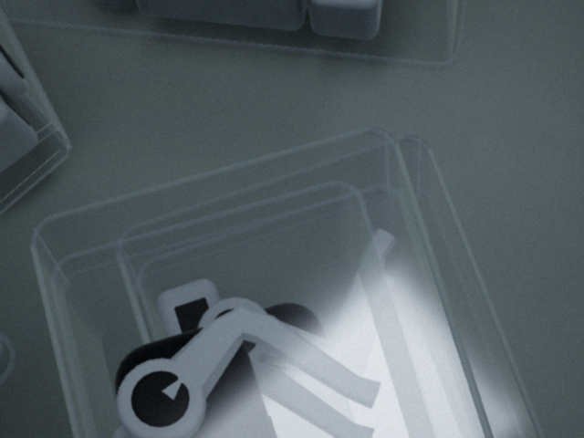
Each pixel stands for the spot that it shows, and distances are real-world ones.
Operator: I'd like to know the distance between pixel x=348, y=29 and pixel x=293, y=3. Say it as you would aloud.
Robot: Two centimetres
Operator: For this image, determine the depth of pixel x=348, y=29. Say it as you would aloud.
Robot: Fifty-two centimetres
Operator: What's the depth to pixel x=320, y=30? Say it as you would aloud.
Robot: Fifty-two centimetres
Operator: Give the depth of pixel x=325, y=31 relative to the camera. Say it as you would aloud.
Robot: Fifty-two centimetres
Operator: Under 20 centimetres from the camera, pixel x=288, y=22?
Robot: No
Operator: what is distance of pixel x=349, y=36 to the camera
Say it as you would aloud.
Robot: Fifty-two centimetres
